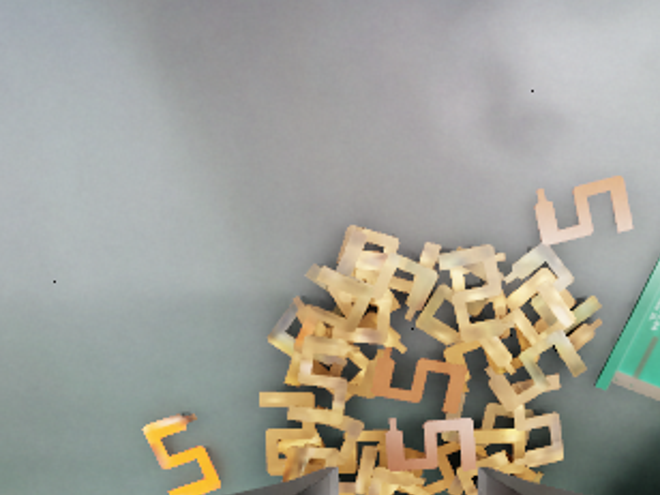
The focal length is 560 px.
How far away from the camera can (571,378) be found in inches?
6.69

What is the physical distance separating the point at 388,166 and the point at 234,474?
11.0cm

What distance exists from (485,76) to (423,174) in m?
0.033

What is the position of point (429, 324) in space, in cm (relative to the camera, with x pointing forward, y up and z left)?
(16.9, -2.4, -3.2)

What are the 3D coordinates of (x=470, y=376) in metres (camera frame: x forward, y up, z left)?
(0.173, -0.041, -0.045)

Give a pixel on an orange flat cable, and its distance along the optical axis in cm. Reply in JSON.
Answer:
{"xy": [395, 440], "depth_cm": 17.4}

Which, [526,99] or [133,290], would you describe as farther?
[133,290]

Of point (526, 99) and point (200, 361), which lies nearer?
point (526, 99)

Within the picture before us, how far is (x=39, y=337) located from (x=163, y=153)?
0.068 metres

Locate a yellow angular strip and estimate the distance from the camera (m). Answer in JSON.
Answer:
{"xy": [335, 412], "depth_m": 0.172}

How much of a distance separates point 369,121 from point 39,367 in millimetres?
125

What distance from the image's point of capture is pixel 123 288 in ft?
0.582

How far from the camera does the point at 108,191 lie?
0.567ft

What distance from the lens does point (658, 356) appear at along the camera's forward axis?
0.164 meters

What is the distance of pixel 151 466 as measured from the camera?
18.7 centimetres

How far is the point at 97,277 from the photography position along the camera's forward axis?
0.178 m

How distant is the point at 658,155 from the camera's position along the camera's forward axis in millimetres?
156

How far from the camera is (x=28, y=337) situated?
0.599 ft
